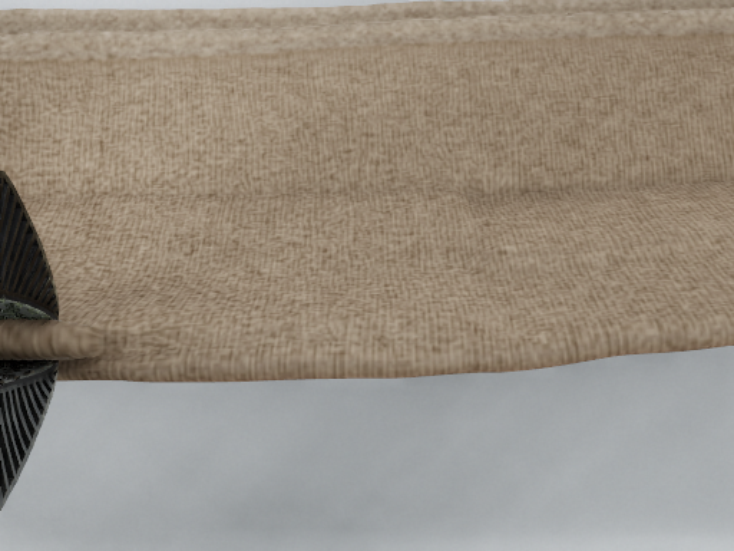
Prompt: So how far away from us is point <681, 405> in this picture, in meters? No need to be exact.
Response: 0.25

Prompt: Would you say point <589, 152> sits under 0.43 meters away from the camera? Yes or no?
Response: Yes.

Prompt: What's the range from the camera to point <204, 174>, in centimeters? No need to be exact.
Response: 26

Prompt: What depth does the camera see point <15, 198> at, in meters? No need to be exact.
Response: 0.16

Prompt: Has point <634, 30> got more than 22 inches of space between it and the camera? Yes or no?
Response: No.

